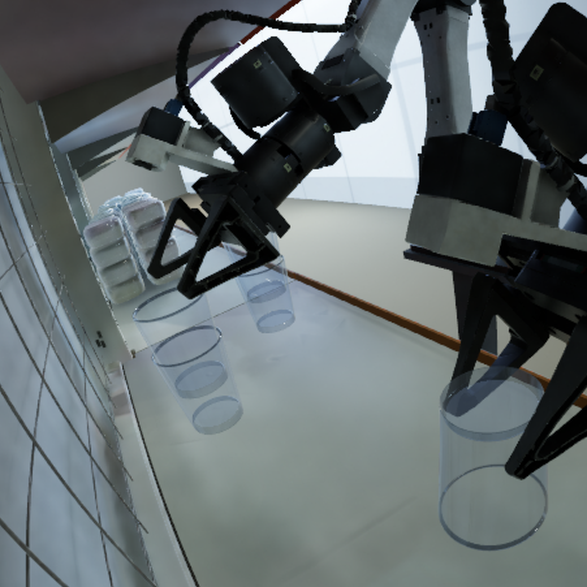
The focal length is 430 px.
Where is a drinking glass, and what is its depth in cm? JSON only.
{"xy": [173, 322], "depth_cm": 32.2}
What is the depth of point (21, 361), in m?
0.288
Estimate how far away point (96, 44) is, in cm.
32.7
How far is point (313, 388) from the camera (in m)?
0.407
